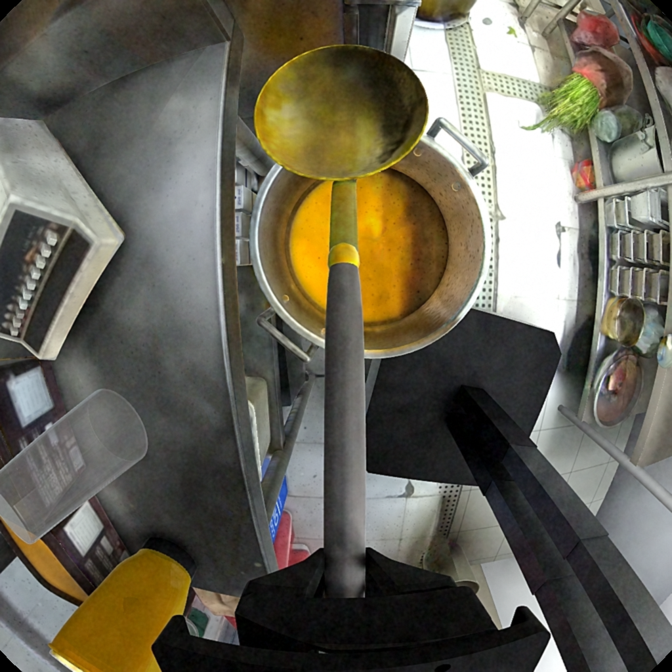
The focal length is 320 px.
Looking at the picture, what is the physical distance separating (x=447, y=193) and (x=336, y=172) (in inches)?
15.88

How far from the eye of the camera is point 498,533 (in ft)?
4.415

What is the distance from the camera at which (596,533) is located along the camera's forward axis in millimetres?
296

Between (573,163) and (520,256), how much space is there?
53.2cm

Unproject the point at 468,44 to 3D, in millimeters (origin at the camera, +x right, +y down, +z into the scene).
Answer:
(557, -1219, 844)

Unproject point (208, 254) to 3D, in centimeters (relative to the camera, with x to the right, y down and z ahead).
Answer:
(-10.3, -6.6, 23.7)

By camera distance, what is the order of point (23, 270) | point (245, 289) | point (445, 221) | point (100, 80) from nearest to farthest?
point (23, 270)
point (100, 80)
point (245, 289)
point (445, 221)

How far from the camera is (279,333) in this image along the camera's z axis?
453mm

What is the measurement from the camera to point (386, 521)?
1338mm

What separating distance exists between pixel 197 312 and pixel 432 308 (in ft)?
1.521

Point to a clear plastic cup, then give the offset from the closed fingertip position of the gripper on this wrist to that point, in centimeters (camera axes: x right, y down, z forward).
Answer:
[86, 458], offset (-21.7, -1.3, 5.8)

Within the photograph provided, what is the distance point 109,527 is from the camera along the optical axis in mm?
318

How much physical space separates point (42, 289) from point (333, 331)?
252 mm

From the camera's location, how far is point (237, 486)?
286 millimetres

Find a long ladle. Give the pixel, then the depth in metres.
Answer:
(312, 130), 0.228 metres

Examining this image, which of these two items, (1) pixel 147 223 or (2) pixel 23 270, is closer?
(2) pixel 23 270

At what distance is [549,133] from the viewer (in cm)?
87.3

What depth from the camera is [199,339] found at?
0.253 m

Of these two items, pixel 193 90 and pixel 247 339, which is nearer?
pixel 193 90
